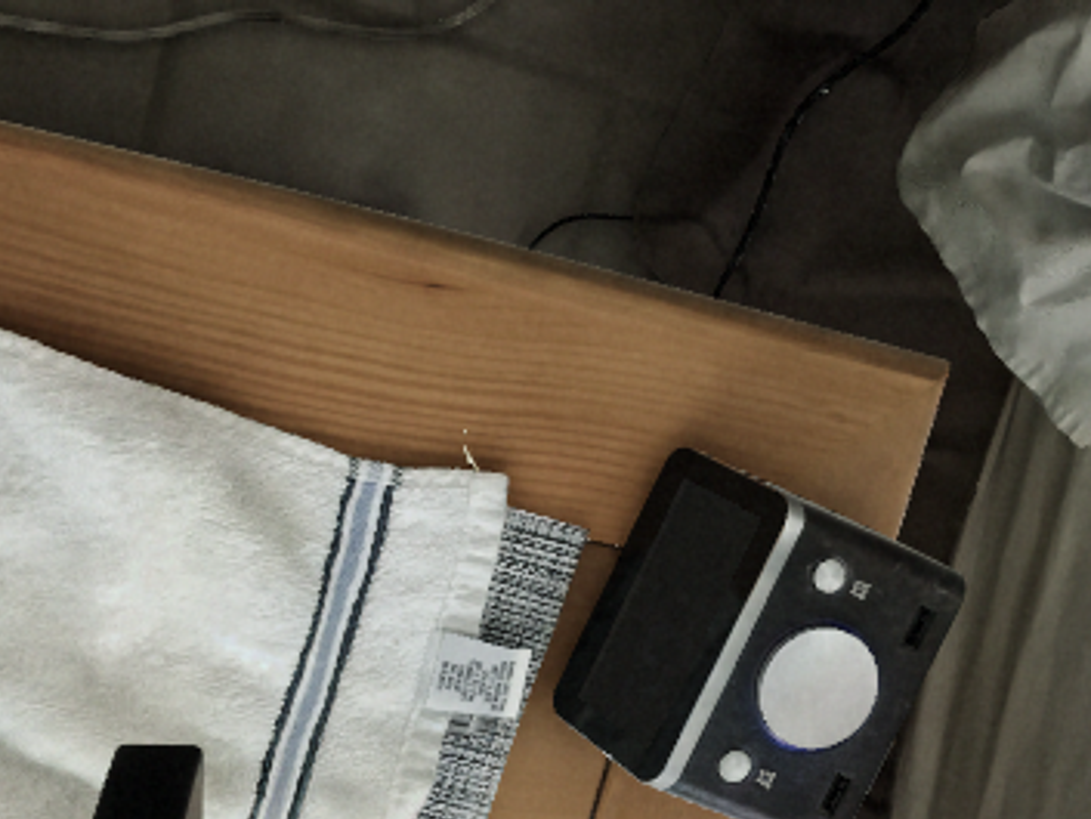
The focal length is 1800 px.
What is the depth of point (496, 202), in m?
1.212
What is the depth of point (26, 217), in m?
0.532
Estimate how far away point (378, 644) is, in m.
0.581
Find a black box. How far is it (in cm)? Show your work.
Position in the image: (826, 635)
Edge pixels: (607, 581), (899, 726)
Size in the image = √((899 - 607)² + (726 - 581)²) = 326 px
True size ≈ 10.1 cm
Distance = focal length · true size / size in the image = 1800 · 10.1 / 326 = 55.8 cm
